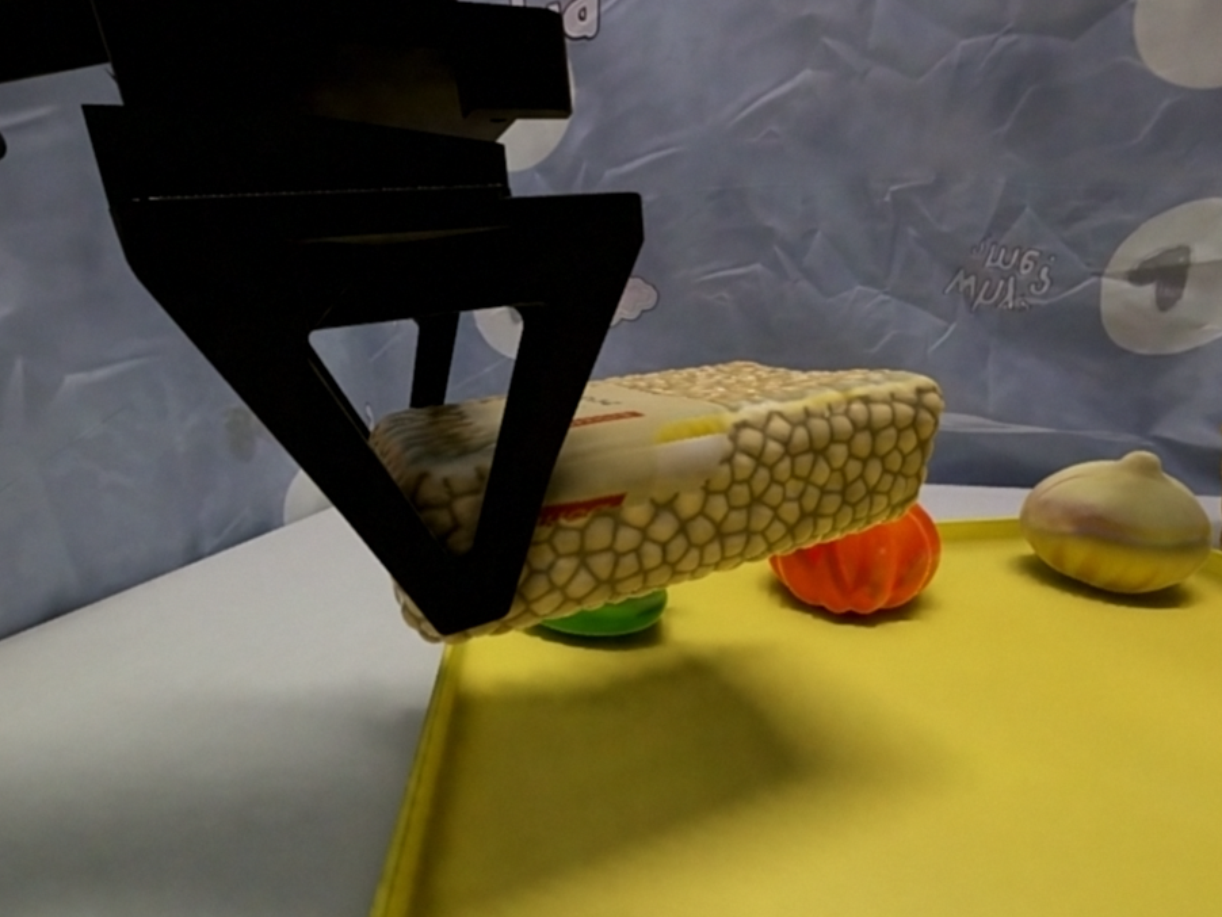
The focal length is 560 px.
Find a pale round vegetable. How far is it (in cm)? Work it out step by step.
Position in the image: (1076, 530)
Opposite edges: (1100, 460), (1131, 593)
Span in the image = √((1131 - 1100)² + (593 - 460)²) = 137 px
True span ≈ 7.3 cm
Distance from the camera = focal length × true span / span in the image = 560 × 7.3 / 137 = 29.8 cm
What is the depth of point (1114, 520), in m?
0.29
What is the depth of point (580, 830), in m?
0.17
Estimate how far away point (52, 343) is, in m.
0.34
